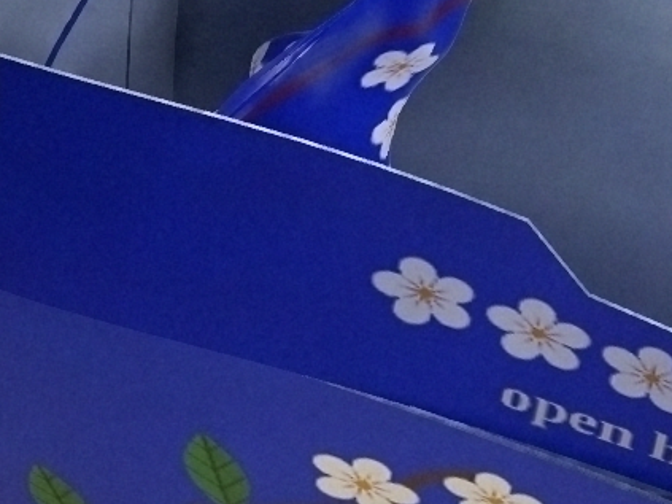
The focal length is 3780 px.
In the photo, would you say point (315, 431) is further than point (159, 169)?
Yes

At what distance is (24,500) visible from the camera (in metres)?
0.506

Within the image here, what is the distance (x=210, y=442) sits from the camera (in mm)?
474

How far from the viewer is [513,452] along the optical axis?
0.450 m

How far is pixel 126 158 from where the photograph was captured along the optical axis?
0.429m

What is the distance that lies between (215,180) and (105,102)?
1.6 cm

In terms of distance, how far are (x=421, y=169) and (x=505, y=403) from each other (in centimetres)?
8.9

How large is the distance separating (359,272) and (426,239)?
0.041 feet

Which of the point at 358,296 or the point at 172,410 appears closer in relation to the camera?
the point at 358,296

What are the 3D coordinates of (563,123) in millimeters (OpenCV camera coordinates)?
(30, -17, 506)

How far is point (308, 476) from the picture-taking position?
473 mm

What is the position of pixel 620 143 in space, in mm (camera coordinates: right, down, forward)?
(38, -14, 505)

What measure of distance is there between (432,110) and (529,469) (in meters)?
0.077

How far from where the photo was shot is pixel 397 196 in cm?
41.9

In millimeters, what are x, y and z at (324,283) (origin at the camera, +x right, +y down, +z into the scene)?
(-1, 4, 437)

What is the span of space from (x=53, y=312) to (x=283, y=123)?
0.119 feet

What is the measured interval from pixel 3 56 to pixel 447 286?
0.186 ft

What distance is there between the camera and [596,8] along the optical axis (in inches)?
18.91

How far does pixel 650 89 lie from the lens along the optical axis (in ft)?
1.612

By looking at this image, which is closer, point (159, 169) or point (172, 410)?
point (159, 169)

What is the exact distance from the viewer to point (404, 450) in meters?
0.459
